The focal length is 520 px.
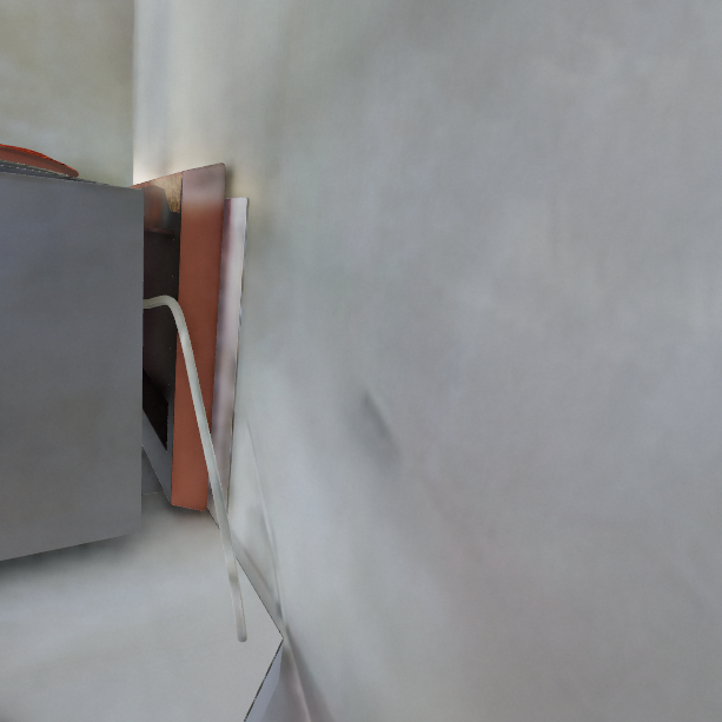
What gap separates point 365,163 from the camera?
0.911 ft

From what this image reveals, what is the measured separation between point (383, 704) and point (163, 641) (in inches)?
6.51

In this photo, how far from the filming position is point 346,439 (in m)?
0.298

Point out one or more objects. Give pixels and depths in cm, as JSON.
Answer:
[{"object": "rectangular panel", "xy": [225, 378], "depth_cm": 46.2}, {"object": "thin whitish cord", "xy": [240, 630], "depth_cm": 35.5}]

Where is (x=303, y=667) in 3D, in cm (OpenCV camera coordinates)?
(-4.3, 21.4, 35.0)

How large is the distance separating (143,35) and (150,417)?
0.567 metres

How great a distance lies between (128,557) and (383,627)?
0.262m

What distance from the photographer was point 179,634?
348mm

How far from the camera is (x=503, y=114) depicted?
0.674 feet

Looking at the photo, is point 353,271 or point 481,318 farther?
point 353,271

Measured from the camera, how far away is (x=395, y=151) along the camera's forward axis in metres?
0.257

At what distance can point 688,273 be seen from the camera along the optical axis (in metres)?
0.156

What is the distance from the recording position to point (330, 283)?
30.9cm

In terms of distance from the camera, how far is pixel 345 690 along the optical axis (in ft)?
0.997

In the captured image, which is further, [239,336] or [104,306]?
[239,336]

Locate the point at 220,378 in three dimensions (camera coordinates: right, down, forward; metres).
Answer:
(-0.135, 0.017, 0.473)

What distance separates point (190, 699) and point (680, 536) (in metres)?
0.290

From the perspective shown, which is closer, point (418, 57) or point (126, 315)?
point (418, 57)
